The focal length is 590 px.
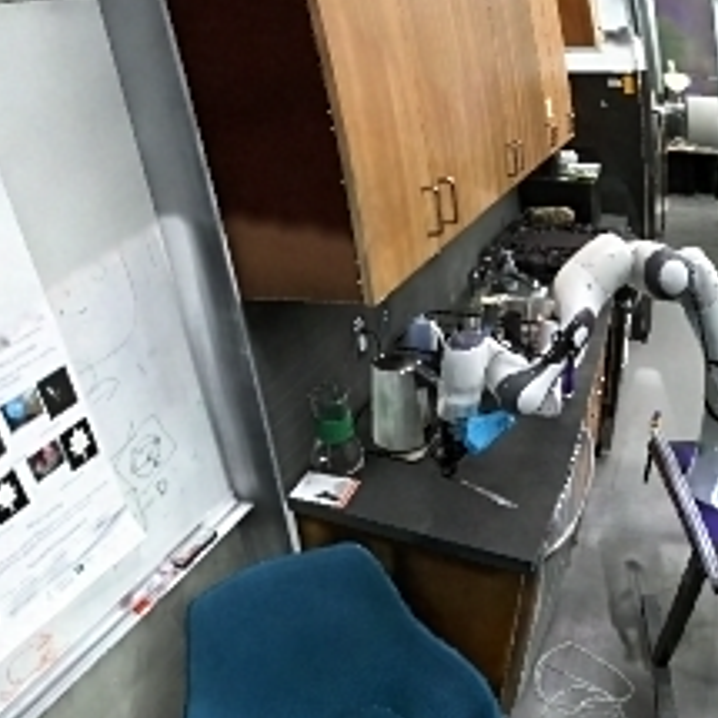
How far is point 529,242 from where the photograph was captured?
277.7 centimetres

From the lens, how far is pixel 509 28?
1916 mm

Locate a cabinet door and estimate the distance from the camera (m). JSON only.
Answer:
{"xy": [439, 141], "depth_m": 1.277}

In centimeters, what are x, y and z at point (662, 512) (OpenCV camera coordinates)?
(138.7, 61.7, 237.7)

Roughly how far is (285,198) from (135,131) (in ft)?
1.159

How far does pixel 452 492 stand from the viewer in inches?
52.70

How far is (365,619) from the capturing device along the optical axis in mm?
1341

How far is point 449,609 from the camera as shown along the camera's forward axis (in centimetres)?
130.8

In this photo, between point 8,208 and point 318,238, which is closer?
point 8,208

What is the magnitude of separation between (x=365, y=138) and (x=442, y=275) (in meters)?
1.292

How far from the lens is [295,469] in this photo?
4.650ft

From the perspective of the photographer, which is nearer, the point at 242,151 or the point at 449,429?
the point at 242,151

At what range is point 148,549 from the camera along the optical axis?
118.9 cm

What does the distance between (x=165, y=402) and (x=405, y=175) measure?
2.232 feet

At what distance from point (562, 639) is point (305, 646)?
1.063 meters

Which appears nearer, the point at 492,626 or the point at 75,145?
the point at 75,145

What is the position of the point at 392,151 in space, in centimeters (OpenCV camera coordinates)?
(7.3, -38.1, 105.9)

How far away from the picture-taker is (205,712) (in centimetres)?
114.8
